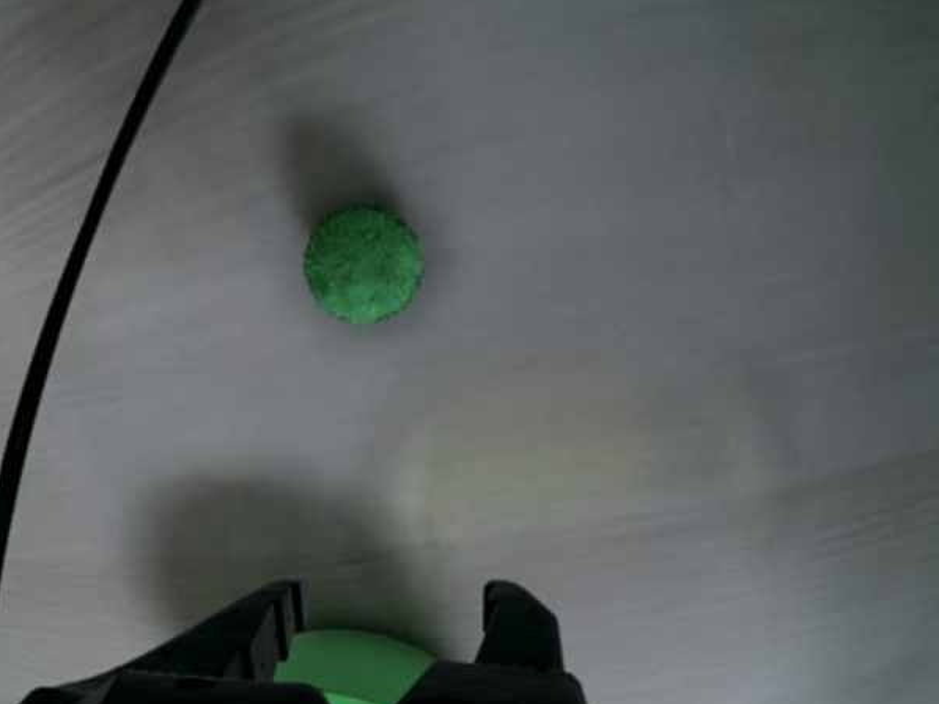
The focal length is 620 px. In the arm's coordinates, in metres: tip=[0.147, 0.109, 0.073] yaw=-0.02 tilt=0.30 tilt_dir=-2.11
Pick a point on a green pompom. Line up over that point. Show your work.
Green pompom: pixel (348, 283)
Where the gripper would land: (404, 473)
Error right in the image: about -0.008 m
Error up in the image: about 0.062 m
Image right, in the arm's axes = (cos(yaw), sin(yaw)) = (cos(-0.02), sin(-0.02)) = (1.000, -0.020)
Image up, in the arm's axes = (-sin(yaw), cos(yaw)) = (0.020, 1.000)
Move = error right * image right + error up * image up = -0.008 * (1.000, -0.020) + 0.062 * (0.020, 1.000) = (-0.007, 0.062) m
New position = tip + move = (0.147, 0.109) + (-0.007, 0.062) = (0.140, 0.171) m
Length of the move = sqrt((-0.007)^2 + 0.062^2) = 0.062 m
Lined up before the move (within 0.02 m)? 0.062 >= 0.02, so no
